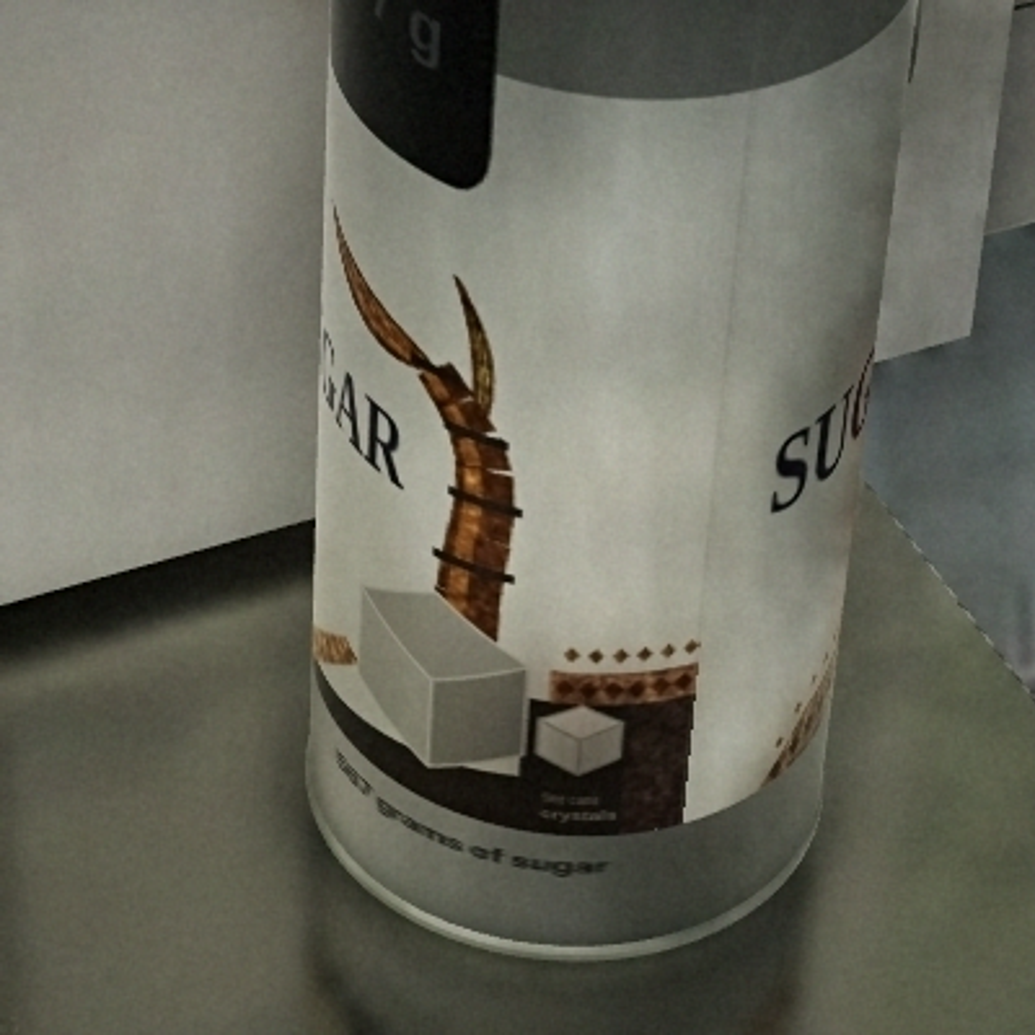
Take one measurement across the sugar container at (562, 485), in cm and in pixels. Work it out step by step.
True span: about 7.4 cm
Edge pixels: (318, 468), (858, 484)
Apparent span = sqrt((858 - 318)^2 + (484 - 468)^2) = 540 px
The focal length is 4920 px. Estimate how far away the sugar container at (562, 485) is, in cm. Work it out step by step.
Depth = focal length * true span / apparent span = 4920 * 7.4 / 540 = 67.4 cm
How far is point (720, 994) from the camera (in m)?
0.705
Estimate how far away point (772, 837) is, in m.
0.712
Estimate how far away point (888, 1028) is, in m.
0.703
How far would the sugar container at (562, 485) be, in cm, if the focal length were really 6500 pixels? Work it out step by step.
Depth = focal length * true span / apparent span = 6500 * 7.4 / 540 = 89.1 cm
